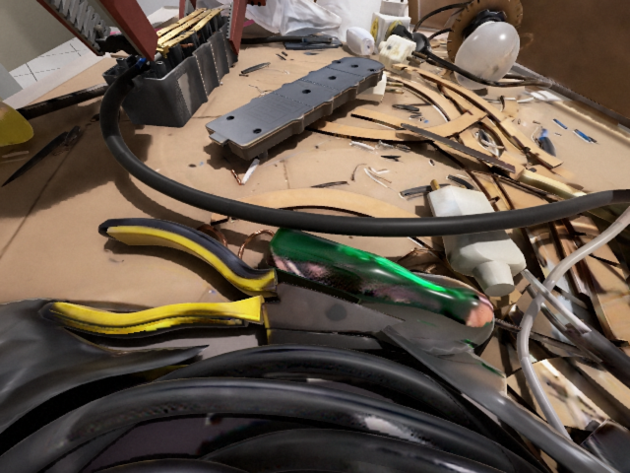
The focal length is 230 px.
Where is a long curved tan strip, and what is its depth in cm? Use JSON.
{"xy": [496, 119], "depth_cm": 20.9}
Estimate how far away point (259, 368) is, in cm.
7.6
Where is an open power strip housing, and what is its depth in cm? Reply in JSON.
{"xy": [189, 73], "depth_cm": 18.6}
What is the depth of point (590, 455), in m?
0.066
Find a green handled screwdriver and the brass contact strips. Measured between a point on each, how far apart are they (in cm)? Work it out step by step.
Green handled screwdriver: pixel (319, 253), depth ≈ 10.0 cm
Brass contact strips: pixel (163, 47), depth ≈ 16.9 cm
Gap in the image plane ≈ 18.4 cm
Depth gap = 16.9 - 10.0 = 6.9 cm
Straight-line distance = √(gap in the image plane² + depth gap²) = √(18.4² + 6.9²) = 19.7 cm
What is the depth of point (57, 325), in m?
0.085
